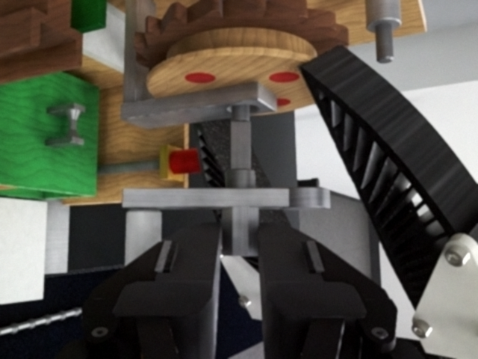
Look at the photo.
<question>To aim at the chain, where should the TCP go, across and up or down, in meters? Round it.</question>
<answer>0.17 m left / 0.13 m down</answer>
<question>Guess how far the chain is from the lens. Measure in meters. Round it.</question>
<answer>0.37 m</answer>
